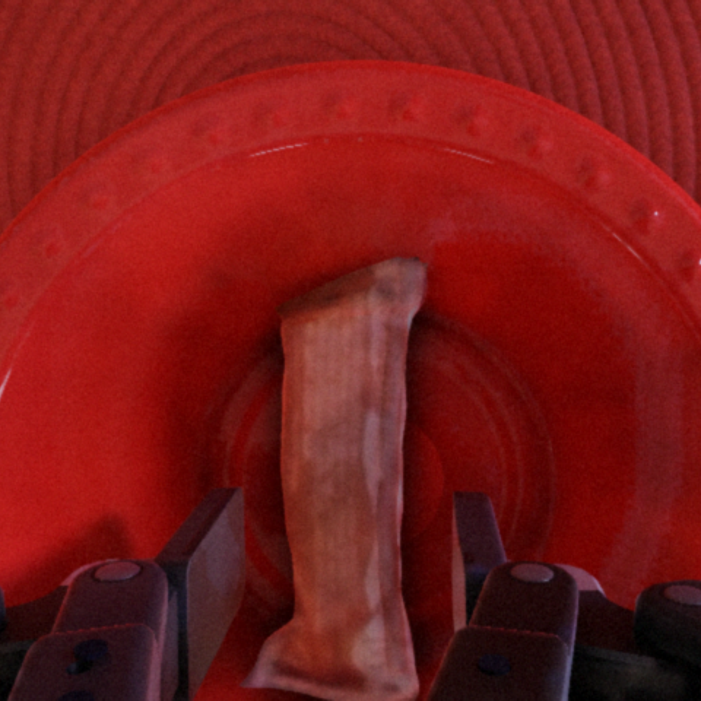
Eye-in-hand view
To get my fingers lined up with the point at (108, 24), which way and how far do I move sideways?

left: 2.1 inches

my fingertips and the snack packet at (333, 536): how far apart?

0.5 inches

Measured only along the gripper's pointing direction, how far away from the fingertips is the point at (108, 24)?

1.6 inches

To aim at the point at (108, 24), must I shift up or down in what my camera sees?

up

